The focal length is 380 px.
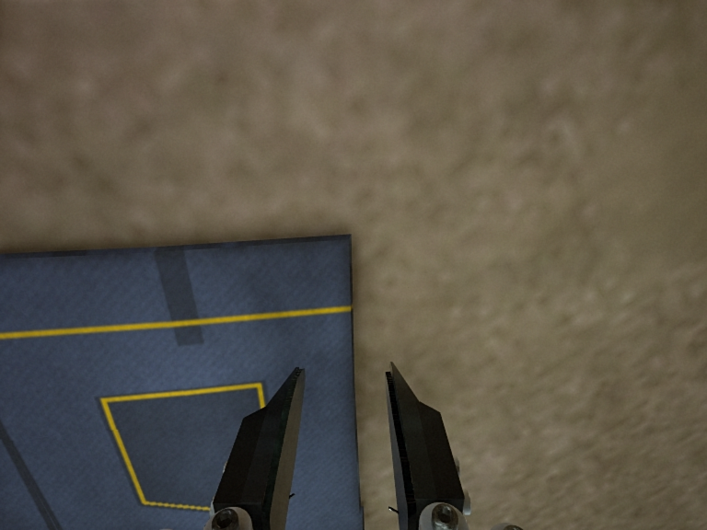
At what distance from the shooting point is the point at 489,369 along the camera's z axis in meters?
0.178

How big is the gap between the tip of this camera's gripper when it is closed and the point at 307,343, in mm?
19

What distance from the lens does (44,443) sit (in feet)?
0.509

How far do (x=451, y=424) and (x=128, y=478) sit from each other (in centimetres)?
15.2

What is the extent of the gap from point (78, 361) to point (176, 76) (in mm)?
108

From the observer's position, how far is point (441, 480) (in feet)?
0.287

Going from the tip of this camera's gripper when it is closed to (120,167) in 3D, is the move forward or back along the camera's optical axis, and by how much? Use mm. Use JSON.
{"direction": "back", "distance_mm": 22}

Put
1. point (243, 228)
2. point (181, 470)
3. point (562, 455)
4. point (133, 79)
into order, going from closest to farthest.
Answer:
point (133, 79)
point (243, 228)
point (181, 470)
point (562, 455)

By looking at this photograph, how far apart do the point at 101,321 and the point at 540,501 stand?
0.255m

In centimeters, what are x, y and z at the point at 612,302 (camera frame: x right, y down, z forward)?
(11.7, 1.7, 17.1)

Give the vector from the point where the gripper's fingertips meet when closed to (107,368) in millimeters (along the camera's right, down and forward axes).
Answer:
(-90, 2, 2)

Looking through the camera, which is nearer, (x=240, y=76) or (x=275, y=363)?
(x=240, y=76)

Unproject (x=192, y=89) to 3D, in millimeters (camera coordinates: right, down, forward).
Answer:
(-48, -53, 114)

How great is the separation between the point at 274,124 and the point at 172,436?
0.446 ft

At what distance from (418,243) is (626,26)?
0.319 feet

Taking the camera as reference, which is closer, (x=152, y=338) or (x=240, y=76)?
(x=240, y=76)

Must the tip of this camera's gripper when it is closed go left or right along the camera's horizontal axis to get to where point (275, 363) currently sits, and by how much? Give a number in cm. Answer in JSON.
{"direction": "left", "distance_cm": 2.8}

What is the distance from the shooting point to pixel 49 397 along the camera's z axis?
146mm

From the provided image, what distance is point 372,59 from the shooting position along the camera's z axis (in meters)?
0.118

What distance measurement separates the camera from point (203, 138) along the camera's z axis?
4.74 inches

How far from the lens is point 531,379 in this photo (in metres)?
0.185

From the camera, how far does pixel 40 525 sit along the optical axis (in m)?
0.174

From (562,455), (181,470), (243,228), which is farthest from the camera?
(562,455)

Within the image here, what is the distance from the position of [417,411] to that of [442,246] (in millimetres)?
66

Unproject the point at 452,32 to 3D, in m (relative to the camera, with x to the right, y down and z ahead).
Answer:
(0.031, -0.072, 0.118)

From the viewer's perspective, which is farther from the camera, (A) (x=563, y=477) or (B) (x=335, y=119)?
(A) (x=563, y=477)

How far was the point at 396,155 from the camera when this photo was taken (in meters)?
0.131
